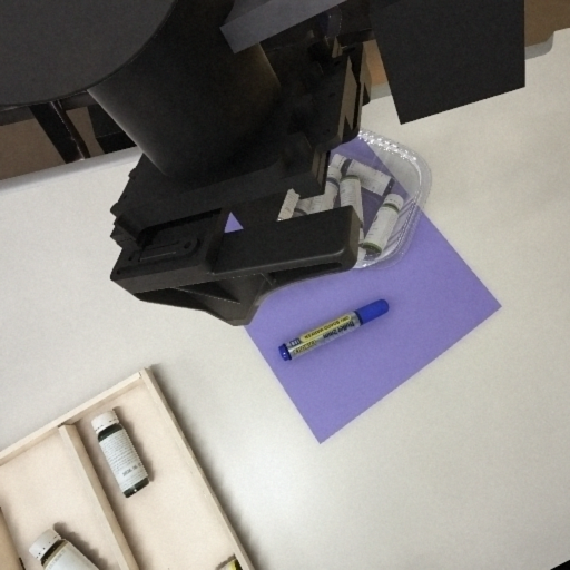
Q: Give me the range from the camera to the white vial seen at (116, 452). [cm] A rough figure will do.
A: 36
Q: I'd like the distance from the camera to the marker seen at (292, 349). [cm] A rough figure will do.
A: 40
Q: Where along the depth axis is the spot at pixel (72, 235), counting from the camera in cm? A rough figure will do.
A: 45
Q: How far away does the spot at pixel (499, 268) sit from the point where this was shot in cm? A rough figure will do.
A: 47
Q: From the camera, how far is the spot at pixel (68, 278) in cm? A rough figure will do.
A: 43
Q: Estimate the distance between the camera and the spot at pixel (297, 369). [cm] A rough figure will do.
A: 42
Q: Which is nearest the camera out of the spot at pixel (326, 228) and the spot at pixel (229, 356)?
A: spot at pixel (326, 228)
